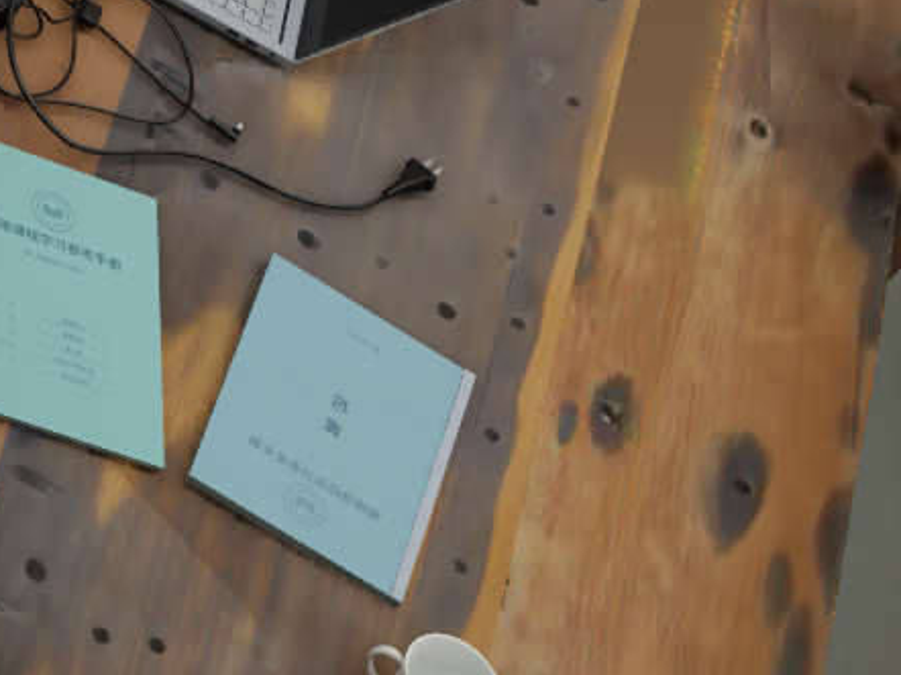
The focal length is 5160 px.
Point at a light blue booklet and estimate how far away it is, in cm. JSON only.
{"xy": [337, 429], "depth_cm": 441.6}
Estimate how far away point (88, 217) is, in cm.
441.1
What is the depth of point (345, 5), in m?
4.676
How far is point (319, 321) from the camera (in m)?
4.484
